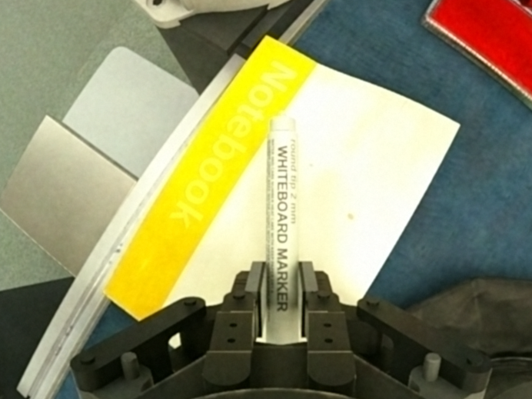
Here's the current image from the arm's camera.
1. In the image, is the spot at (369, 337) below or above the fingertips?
below
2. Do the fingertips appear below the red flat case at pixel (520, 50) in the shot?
yes
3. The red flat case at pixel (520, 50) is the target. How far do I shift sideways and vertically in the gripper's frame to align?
right: 7.3 in; up: 5.5 in
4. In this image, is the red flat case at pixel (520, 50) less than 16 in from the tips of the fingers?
yes
